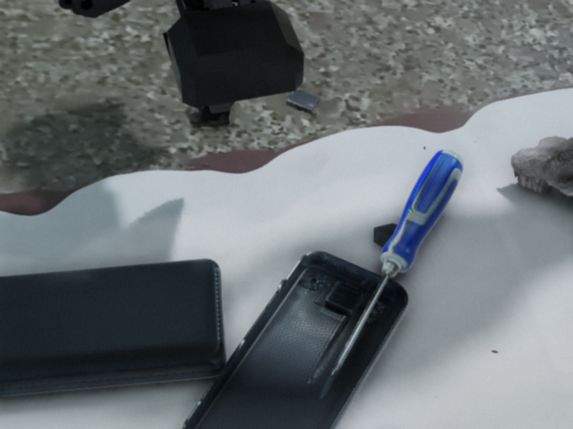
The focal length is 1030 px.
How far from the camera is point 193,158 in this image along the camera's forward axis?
2.156ft

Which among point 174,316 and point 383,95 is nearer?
point 174,316

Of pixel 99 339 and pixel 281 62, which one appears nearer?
pixel 281 62

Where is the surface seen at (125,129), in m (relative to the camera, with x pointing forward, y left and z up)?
(0.675, 0.106, 0.056)

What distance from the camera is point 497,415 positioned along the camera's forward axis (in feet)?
1.749

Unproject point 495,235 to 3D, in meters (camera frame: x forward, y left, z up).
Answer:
(0.608, -0.124, -0.013)

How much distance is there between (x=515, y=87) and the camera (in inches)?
27.07

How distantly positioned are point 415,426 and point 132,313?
162 millimetres

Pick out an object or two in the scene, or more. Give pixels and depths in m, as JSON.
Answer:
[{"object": "small grey scrap", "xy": [309, 100], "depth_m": 0.682}, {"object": "black power bank", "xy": [120, 302], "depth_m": 0.561}, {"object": "blue screwdriver", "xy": [406, 246], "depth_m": 0.579}]

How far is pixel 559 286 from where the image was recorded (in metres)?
0.583

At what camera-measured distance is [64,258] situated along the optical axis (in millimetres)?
609

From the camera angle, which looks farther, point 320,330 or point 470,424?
point 320,330

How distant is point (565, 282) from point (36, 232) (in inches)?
12.36

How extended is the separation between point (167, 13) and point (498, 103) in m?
0.248

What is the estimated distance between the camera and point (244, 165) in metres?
0.651

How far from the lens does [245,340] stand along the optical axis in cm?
55.7

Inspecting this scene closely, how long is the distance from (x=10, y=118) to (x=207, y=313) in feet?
0.743

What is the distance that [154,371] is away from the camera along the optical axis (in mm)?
539
